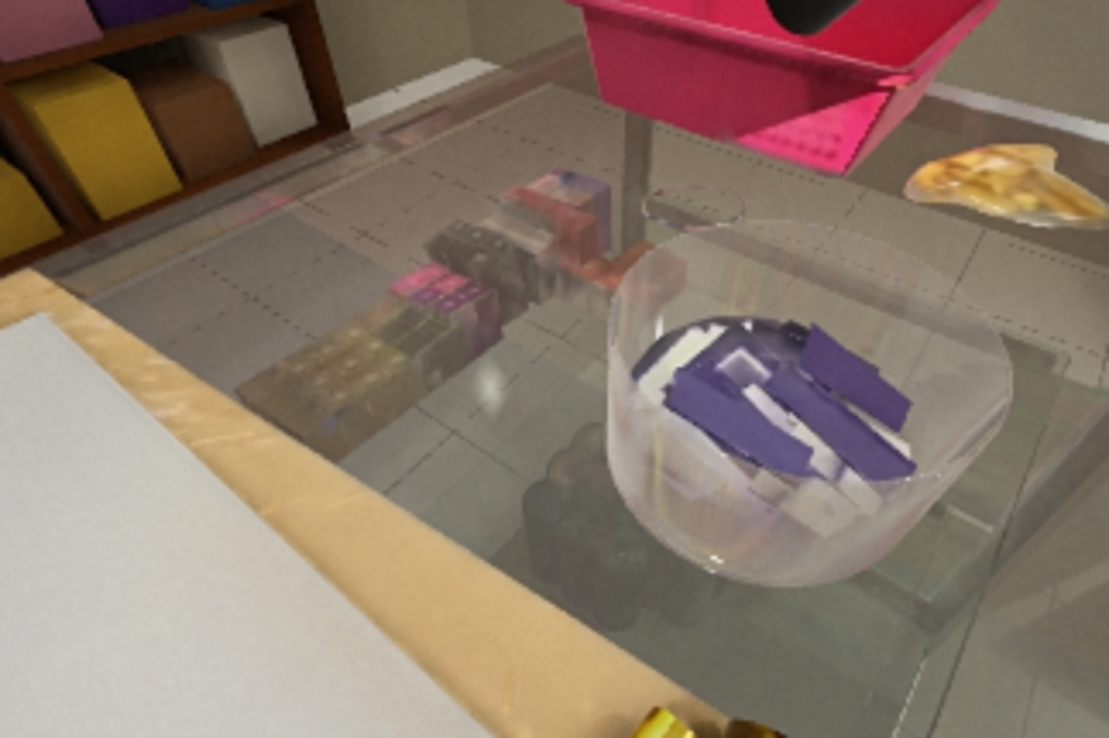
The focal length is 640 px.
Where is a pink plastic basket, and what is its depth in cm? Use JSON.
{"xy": [715, 18], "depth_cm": 57.2}
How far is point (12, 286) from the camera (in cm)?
33.2
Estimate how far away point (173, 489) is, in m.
0.244
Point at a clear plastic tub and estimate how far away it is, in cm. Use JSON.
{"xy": [918, 314], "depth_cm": 24.4}
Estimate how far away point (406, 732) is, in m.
0.187
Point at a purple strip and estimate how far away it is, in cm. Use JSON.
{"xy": [842, 430], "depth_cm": 23.5}
